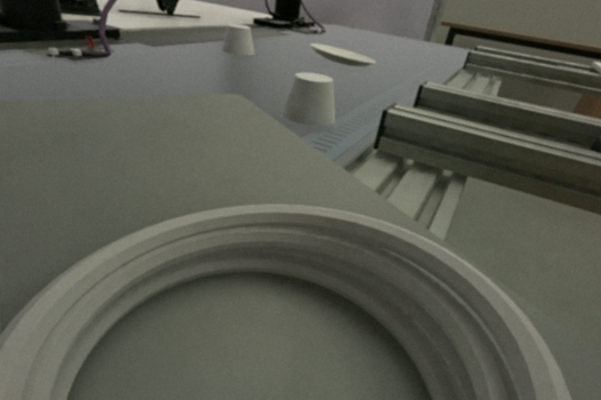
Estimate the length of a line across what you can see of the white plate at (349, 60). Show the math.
True span: about 9.4 cm
Opposite edges: (312, 48), (370, 64)
Span in the image = sqrt((370 - 312)^2 + (64 - 48)^2) = 60 px
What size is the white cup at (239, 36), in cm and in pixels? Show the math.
True span: about 4.0 cm
Opposite edges: (237, 54), (241, 25)
Span in the image = sqrt((241 - 237)^2 + (54 - 25)^2) = 29 px
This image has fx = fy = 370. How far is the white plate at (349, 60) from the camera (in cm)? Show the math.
Depth = focal length * true span / span in the image = 370 * 9.4 / 60 = 58.0 cm
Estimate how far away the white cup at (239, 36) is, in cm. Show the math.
Depth = focal length * true span / span in the image = 370 * 4.0 / 29 = 51.0 cm
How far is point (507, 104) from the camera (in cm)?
33.5
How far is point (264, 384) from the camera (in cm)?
9.6
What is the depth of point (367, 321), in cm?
12.0
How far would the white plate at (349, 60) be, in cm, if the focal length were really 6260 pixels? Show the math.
Depth = focal length * true span / span in the image = 6260 * 9.4 / 60 = 980.7 cm
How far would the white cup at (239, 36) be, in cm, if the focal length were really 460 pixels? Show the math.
Depth = focal length * true span / span in the image = 460 * 4.0 / 29 = 63.4 cm
